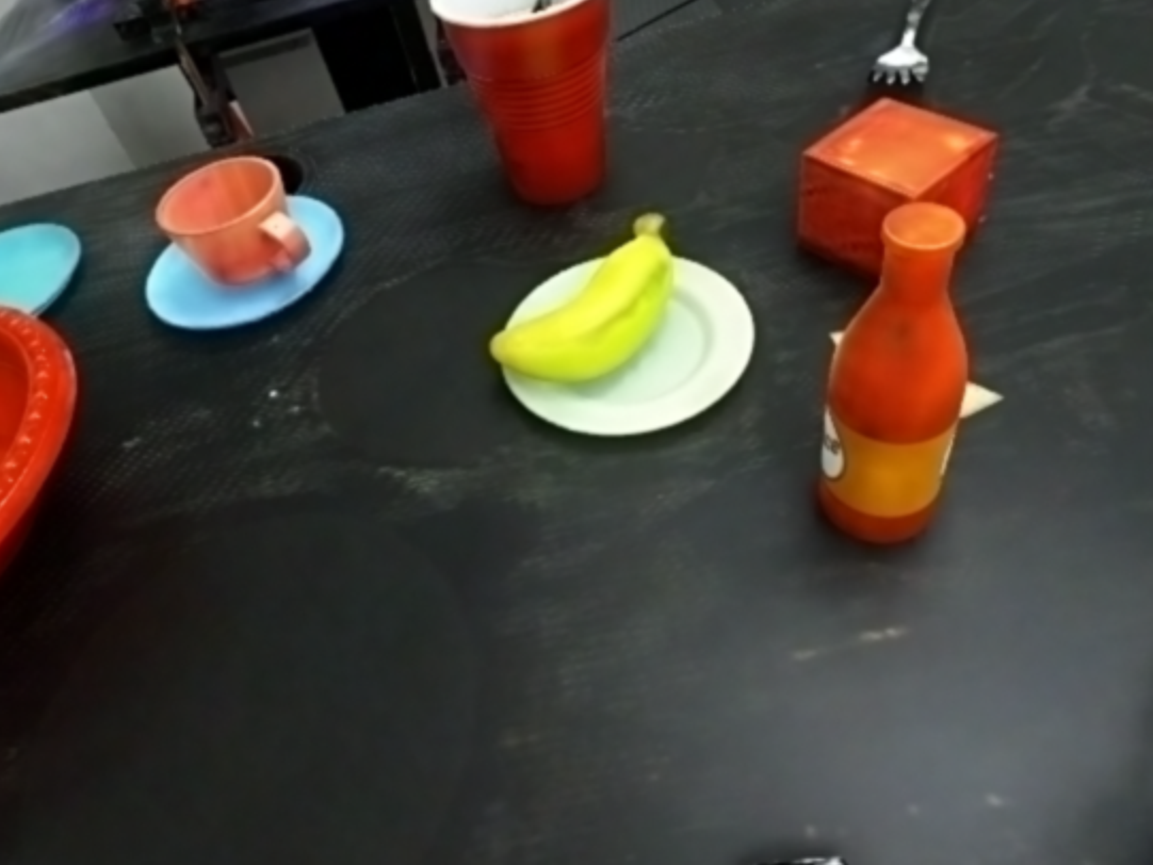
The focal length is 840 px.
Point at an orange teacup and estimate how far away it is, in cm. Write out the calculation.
Pixel: (248, 241)
Edges: (179, 248), (287, 202)
Size in the image = √((287 − 179)² + (248 − 202)²) = 117 px
Physical size ≈ 5.3 cm
Depth = focal length × physical size / size in the image = 840 × 5.3 / 117 = 38.1 cm
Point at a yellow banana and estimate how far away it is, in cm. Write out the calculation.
Pixel: (567, 344)
Edges: (526, 376), (671, 257)
Size in the image = √((671 − 526)² + (376 − 257)²) = 188 px
Physical size ≈ 7.2 cm
Depth = focal length × physical size / size in the image = 840 × 7.2 / 188 = 32.2 cm
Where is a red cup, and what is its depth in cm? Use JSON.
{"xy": [559, 148], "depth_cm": 37.8}
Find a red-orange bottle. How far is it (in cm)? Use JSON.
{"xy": [879, 410], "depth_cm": 21.0}
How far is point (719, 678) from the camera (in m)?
0.23
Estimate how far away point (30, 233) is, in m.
0.47
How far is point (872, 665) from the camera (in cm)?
22.8
